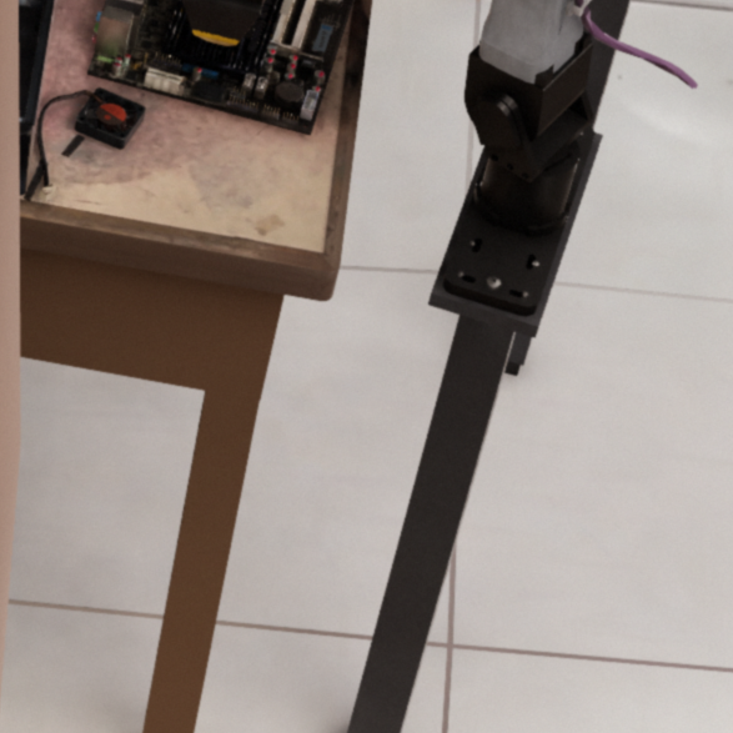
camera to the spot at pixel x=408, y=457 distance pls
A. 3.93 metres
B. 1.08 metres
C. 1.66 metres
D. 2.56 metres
A.
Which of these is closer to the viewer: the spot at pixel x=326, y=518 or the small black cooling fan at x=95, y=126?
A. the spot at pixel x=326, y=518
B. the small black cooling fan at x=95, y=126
B.
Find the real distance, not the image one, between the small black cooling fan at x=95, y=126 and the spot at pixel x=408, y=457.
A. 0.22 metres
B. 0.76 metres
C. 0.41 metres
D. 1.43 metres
B.
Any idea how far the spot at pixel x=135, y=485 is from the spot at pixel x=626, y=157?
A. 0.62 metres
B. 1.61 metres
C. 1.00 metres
A.
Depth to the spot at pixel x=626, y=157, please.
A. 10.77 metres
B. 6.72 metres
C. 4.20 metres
C.
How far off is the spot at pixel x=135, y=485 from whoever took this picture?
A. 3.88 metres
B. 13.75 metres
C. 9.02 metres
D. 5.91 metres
A.
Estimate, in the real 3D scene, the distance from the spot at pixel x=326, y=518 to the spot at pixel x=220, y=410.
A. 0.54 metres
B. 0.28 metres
A.
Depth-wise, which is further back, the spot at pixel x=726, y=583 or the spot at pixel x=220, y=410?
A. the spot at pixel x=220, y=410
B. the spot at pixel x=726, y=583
B.
